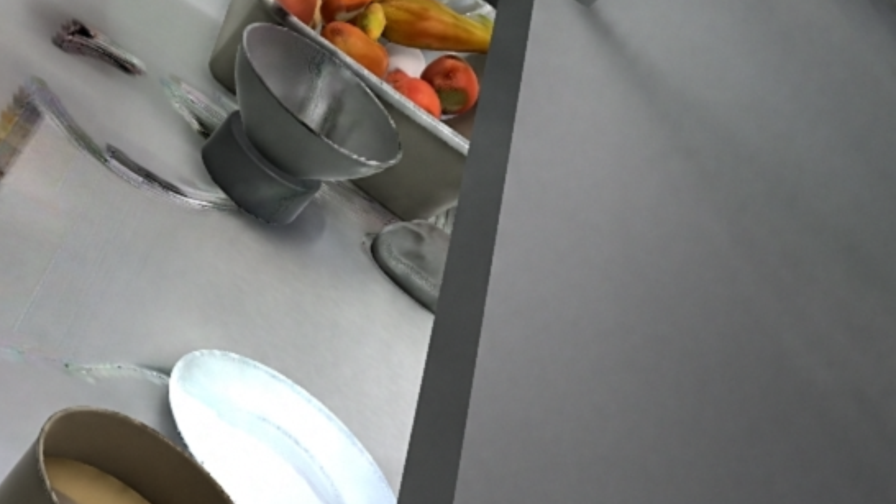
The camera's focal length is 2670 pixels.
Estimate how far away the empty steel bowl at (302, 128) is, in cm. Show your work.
Real span ≈ 14.0 cm
Opposite edges: (238, 46), (368, 175)
Span in pixels = √((368 - 238)² + (175 - 46)²) = 183 px
Distance = focal length · real span / span in pixels = 2670 · 14.0 / 183 = 204.3 cm
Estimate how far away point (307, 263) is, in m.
2.058
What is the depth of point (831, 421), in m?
1.053
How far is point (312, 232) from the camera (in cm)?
210.9
